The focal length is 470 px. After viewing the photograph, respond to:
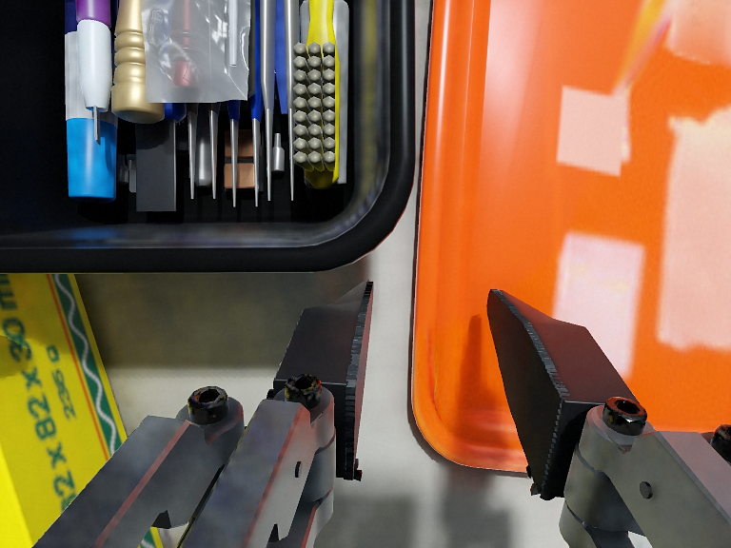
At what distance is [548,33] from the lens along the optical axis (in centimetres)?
14.5

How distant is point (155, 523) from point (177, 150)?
0.390 feet

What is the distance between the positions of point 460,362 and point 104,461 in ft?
0.365

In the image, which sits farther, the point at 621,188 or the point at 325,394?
the point at 621,188

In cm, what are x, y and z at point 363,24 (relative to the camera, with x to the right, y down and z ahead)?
(-0.1, -6.5, 12.1)

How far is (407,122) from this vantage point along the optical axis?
3.45 inches

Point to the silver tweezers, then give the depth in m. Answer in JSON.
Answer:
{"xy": [269, 24], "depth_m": 0.128}

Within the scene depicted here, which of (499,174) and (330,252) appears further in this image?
(499,174)

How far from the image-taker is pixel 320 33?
0.413 ft

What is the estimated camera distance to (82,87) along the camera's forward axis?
12.1cm

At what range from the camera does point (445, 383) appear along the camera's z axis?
0.143m

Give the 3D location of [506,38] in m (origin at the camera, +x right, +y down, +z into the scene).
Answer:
(0.044, -0.074, 0.146)

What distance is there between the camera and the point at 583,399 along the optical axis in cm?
7.3

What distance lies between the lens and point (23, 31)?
5.00 inches

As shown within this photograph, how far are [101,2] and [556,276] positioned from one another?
0.149 meters

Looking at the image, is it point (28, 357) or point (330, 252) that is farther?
point (28, 357)

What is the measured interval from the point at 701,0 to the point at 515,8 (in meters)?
0.056

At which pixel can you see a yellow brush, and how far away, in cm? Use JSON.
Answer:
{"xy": [315, 85], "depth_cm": 11.5}

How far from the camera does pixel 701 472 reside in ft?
0.161
